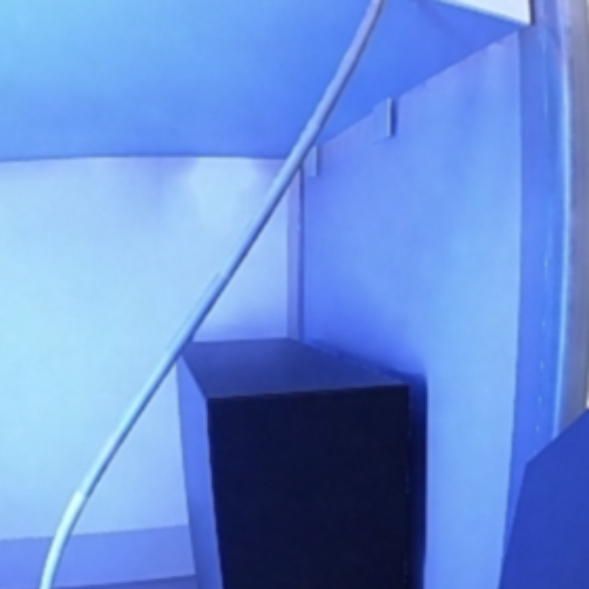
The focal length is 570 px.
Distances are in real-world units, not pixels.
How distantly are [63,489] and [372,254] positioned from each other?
634 mm

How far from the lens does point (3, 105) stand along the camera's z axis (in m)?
0.552

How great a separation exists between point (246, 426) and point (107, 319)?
496mm

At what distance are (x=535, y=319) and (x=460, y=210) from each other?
0.140 meters

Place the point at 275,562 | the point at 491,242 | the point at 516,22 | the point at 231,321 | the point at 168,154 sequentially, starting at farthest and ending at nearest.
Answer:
the point at 231,321, the point at 168,154, the point at 275,562, the point at 491,242, the point at 516,22

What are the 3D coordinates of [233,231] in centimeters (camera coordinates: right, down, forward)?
(-10.0, -10.3, 92.8)

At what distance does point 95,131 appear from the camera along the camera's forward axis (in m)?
0.703

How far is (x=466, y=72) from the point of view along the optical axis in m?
0.469

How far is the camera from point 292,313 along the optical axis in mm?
957

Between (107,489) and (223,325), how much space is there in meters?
0.338

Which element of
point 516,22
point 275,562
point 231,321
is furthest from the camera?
point 231,321

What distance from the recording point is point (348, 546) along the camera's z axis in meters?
0.490

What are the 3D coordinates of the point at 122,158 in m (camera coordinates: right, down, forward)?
(-0.279, -0.221, 0.876)

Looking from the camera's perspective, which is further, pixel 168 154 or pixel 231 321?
pixel 231 321

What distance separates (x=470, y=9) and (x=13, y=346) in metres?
0.796

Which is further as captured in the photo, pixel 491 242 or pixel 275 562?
pixel 275 562

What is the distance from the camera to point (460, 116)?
481 millimetres

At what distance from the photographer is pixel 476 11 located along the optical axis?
0.360 m

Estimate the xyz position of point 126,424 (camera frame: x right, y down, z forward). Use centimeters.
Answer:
(-8.6, 6.3, 27.4)

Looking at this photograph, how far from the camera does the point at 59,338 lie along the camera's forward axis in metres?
0.859

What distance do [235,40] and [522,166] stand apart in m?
0.251

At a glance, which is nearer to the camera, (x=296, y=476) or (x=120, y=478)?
(x=296, y=476)

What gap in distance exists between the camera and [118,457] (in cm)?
88.7
